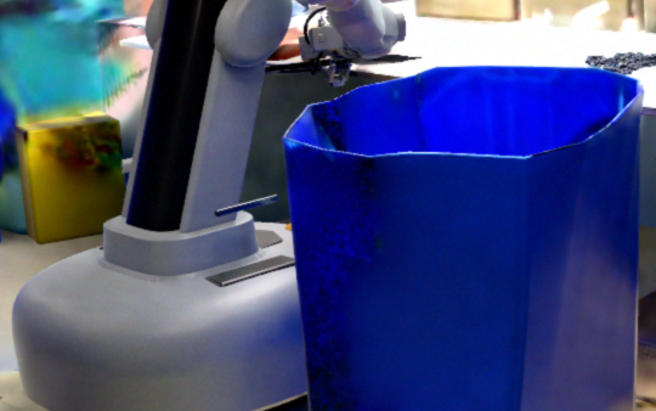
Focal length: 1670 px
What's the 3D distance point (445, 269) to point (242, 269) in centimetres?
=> 61
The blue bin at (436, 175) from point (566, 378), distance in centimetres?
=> 44
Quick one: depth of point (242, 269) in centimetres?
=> 288
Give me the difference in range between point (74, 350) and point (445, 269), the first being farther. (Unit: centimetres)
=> 40
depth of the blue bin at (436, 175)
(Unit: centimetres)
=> 231
